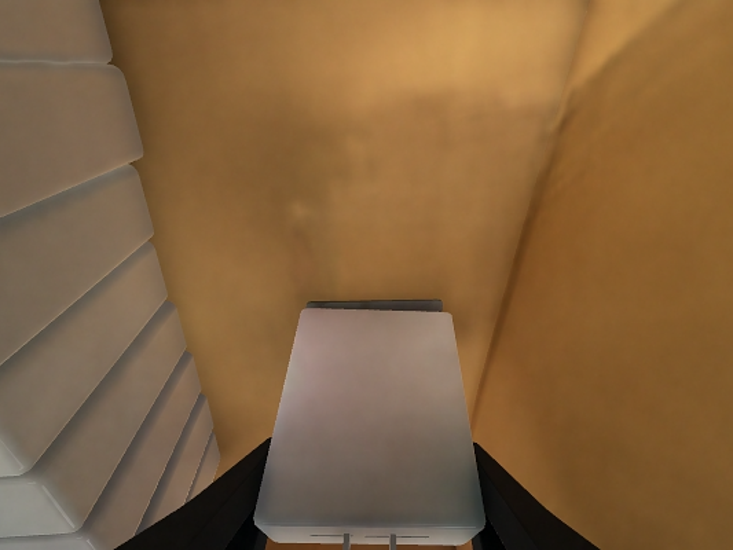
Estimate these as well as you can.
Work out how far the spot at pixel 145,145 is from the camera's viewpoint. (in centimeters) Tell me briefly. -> Somewhere near 10.0 centimetres.
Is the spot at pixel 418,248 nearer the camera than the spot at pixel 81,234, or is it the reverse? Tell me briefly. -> The spot at pixel 81,234, I think.
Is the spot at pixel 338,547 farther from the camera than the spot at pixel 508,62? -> yes
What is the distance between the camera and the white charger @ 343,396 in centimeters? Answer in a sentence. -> I'd say 9.9 centimetres.
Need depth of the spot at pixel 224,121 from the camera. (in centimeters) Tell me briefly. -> About 9.7 centimetres from the camera.
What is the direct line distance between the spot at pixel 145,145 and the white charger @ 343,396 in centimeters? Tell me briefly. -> 8.9 centimetres
